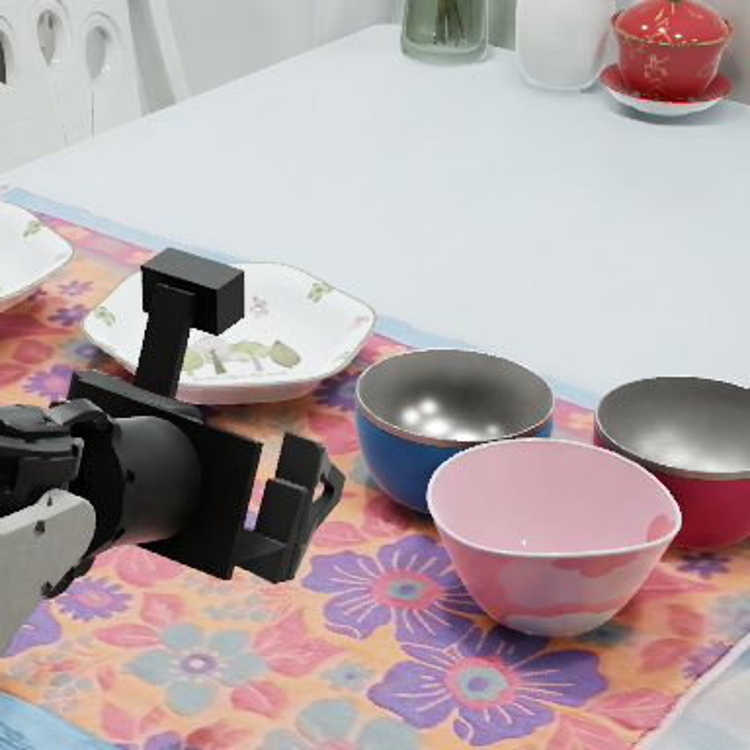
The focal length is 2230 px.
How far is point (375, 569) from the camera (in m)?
1.311
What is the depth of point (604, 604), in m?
1.223
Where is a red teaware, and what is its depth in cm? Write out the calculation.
Position in the image: (694, 26)
Endpoints: (615, 22), (724, 22)
Apparent size = 724 - 615 = 109 px
Physical size ≈ 9.5 cm
Depth = focal length * physical size / apparent size = 2230 * 9.5 / 109 = 194.4 cm
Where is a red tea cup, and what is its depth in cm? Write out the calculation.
Position in the image: (674, 67)
Endpoints: (617, 53), (718, 61)
Apparent size = sqrt((718 - 617)^2 + (61 - 53)^2) = 101 px
Physical size ≈ 8.9 cm
Depth = focal length * physical size / apparent size = 2230 * 8.9 / 101 = 196.5 cm
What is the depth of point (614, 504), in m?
1.300
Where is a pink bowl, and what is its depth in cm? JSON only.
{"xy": [567, 500], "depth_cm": 131.3}
